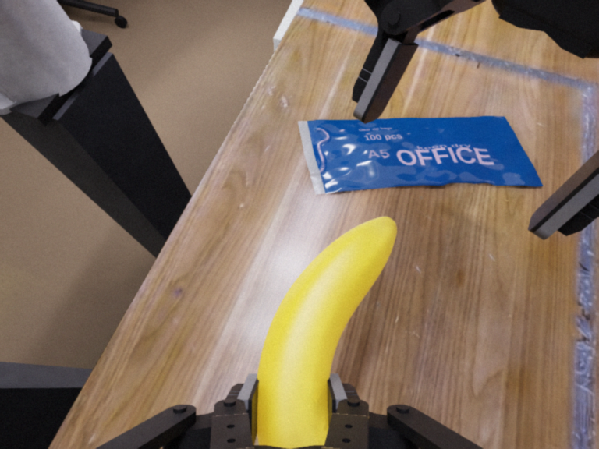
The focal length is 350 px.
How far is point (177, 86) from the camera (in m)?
1.672
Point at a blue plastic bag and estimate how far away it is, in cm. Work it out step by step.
Position in the image: (438, 151)
Edges: (305, 157), (523, 149)
Size in the image = √((523 − 305)² + (157 − 149)²) = 218 px
Actual size ≈ 29.0 cm
Depth = focal length × actual size ÷ size in the image = 350 × 29.0 ÷ 218 = 46.6 cm
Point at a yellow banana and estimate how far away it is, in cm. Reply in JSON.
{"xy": [289, 366], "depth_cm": 16.3}
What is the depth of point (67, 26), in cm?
48.9
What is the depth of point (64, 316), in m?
1.227
